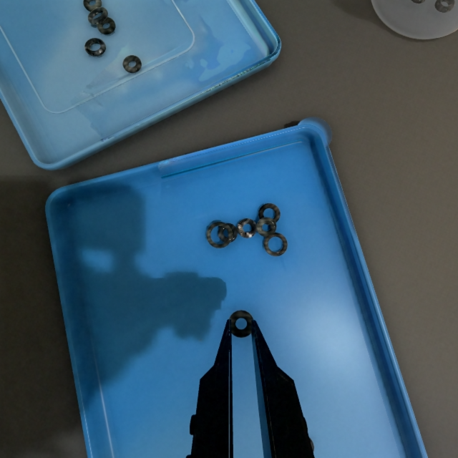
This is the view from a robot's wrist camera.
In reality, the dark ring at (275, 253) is 1.7 cm wide.
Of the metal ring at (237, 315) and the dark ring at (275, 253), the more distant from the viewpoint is the dark ring.
